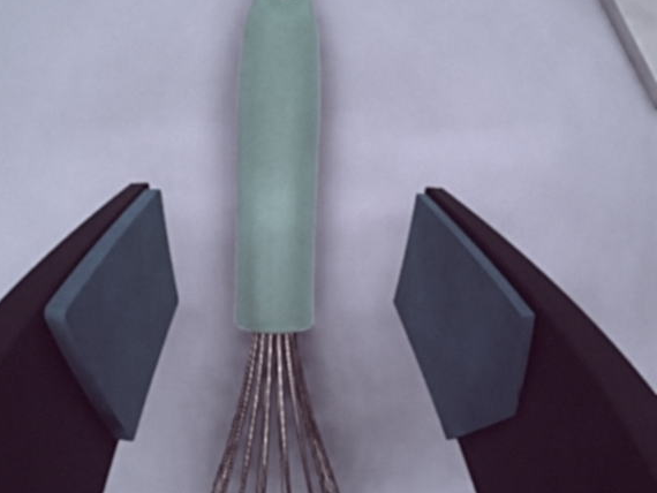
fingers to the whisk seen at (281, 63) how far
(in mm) 53
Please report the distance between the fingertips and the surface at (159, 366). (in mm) 74
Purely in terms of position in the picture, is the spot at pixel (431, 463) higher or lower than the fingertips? lower
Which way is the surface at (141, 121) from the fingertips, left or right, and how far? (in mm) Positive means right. -50
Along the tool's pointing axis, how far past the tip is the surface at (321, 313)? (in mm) 25
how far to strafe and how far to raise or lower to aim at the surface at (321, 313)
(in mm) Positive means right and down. [12, 40]
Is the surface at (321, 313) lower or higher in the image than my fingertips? lower
